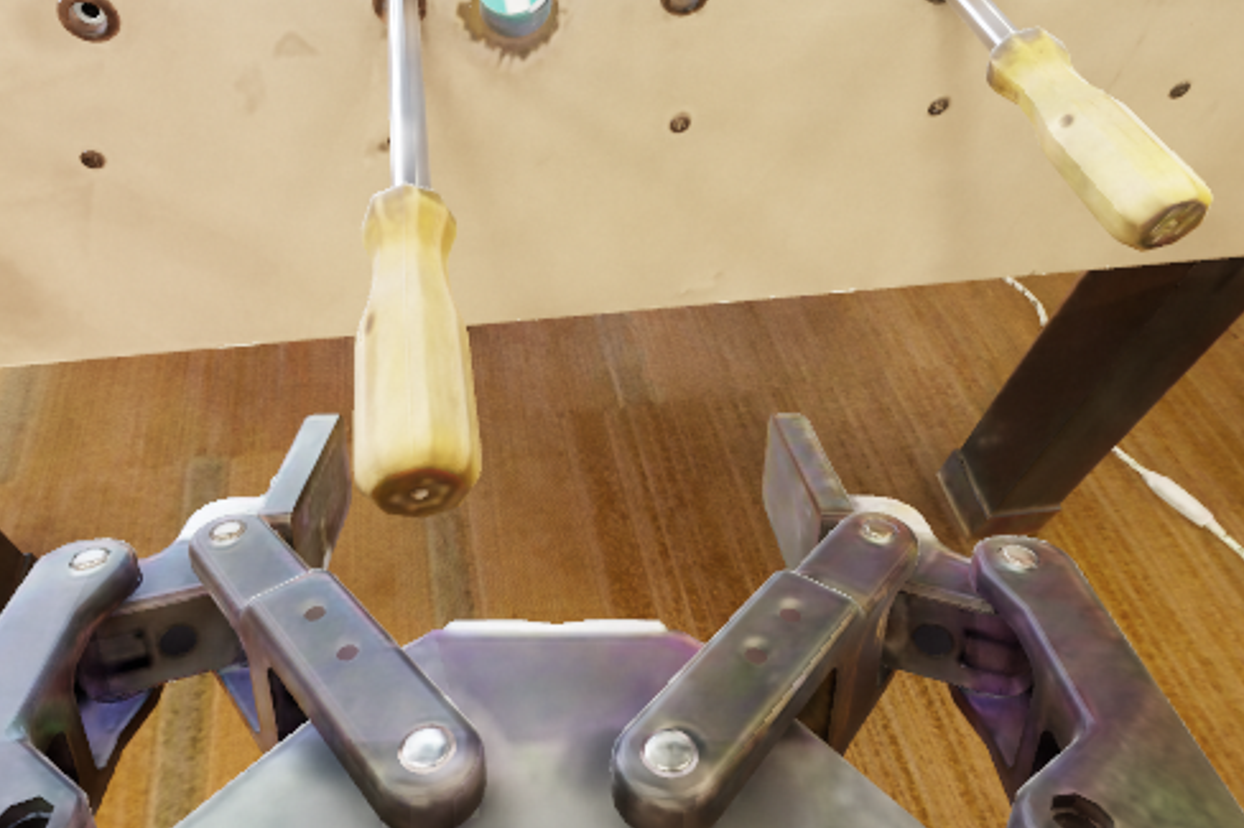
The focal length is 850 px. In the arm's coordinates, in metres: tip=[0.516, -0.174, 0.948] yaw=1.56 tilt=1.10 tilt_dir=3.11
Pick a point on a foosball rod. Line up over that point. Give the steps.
Foosball rod: at (1150, 210)
Going straight down, the gripper lands: below the image
Gap right in the image: about 0.234 m
Gap up in the image: about 0.143 m
Image right, in the arm's axes = (cos(yaw), sin(yaw)) = (cos(1.56), sin(1.56)) = (0.011, 1.000)
Image up, in the arm's axes = (-sin(yaw), cos(yaw)) = (-1.000, 0.011)
Move = gap right * image right + gap up * image up = 0.234 * (0.011, 1.000) + 0.143 * (-1.000, 0.011) = (-0.140, 0.236) m
Goal = tip + move = (0.516, -0.174) + (-0.140, 0.236) = (0.376, 0.062) m
Length of the move = sqrt((-0.140)^2 + 0.236^2) = 0.274 m
Lined up before the move (within 0.02 m)? 0.274 >= 0.02, so no
